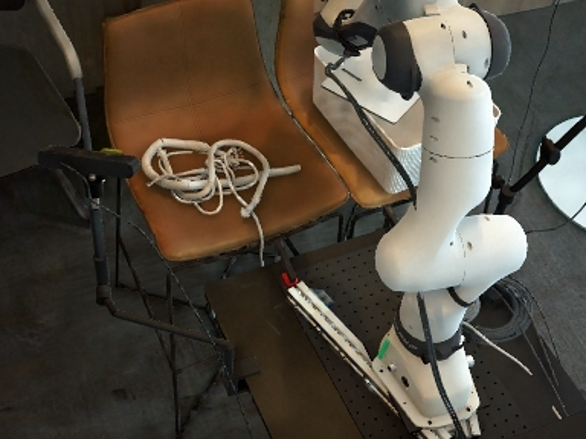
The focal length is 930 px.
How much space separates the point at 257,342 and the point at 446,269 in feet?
1.678

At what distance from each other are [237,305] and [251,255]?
3.305 feet

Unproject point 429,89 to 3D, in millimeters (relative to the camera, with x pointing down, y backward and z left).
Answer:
(-196, -1392, -205)

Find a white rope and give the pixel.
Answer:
(170, 144)

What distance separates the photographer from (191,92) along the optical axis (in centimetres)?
221.5

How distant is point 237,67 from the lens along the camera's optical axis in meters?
2.235

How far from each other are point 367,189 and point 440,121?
0.733m

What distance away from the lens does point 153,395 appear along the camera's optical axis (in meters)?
2.561

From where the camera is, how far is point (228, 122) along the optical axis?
7.364ft

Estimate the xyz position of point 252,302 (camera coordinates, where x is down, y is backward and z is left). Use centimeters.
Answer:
(17.0, -189.3, 8.3)

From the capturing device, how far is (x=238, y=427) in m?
2.519

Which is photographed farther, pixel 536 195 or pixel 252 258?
pixel 536 195

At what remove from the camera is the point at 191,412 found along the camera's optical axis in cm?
251.9

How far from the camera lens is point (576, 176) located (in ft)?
10.485

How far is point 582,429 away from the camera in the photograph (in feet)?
5.369

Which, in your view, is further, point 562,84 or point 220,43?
point 562,84

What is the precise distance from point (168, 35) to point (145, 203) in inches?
15.28

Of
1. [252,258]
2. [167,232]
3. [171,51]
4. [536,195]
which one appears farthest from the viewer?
[536,195]
